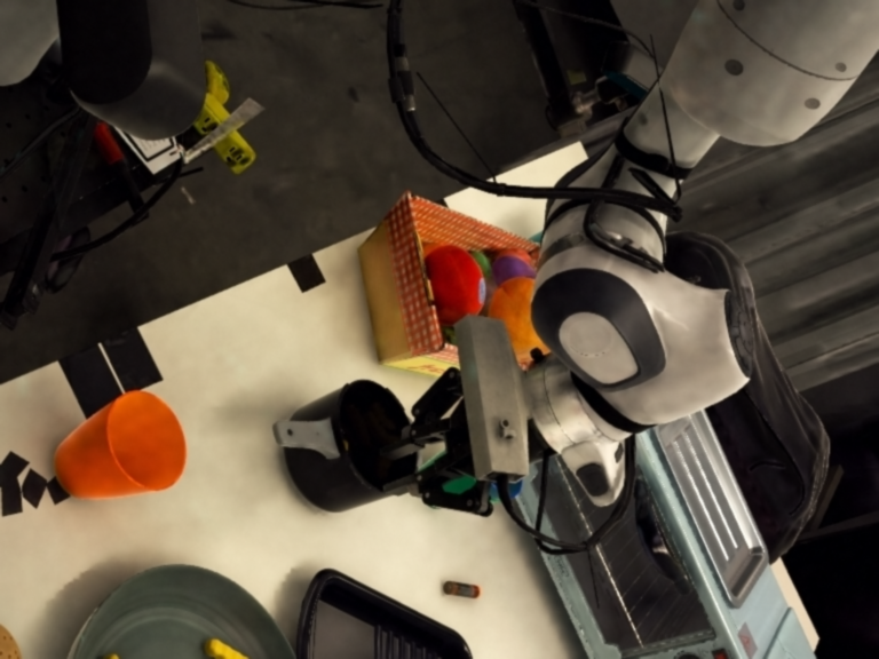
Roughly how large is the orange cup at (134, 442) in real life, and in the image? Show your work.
Actual size ≈ 9.8 cm
Opposite edges: (54, 459), (182, 433)
Apparent size = √((182 − 54)² + (459 − 433)²) = 131 px
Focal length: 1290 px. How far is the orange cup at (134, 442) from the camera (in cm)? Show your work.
Distance from the camera = focal length × actual size ÷ apparent size = 1290 × 9.8 ÷ 131 = 96.5 cm
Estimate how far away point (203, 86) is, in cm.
37.3
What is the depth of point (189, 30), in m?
0.37
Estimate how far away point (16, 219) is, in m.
1.03
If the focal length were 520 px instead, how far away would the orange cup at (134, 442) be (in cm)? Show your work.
Distance from the camera = focal length × actual size ÷ apparent size = 520 × 9.8 ÷ 131 = 38.9 cm
